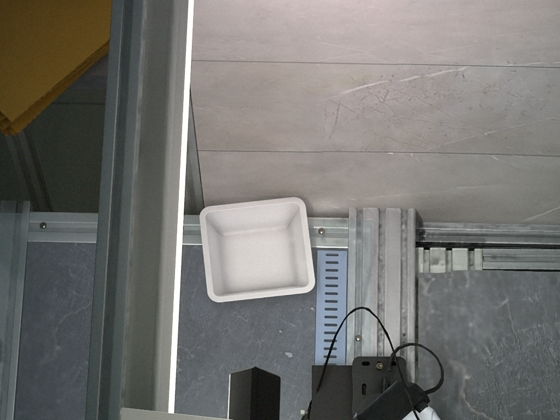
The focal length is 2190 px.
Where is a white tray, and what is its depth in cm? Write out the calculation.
Position in the image: (235, 257)
Edge pixels: (203, 255), (310, 243)
Span in the image = sqrt((310 - 203)**2 + (255 - 243)**2) = 108 px
True span ~ 14.2 cm
Distance = focal length * true span / span in the image = 2190 * 14.2 / 108 = 287.9 cm
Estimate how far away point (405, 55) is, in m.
2.533
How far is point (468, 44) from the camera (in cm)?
250.4
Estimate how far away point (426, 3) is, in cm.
241.7
